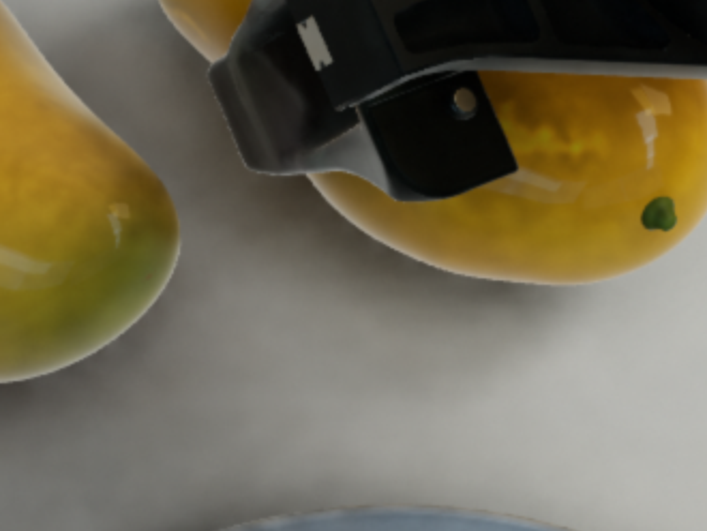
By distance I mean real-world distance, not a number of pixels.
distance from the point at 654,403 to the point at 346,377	5.7 cm
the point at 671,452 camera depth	34.4 cm
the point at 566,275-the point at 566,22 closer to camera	the point at 566,22
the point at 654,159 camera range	31.7 cm
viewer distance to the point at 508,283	36.4 cm
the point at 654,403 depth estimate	35.0 cm
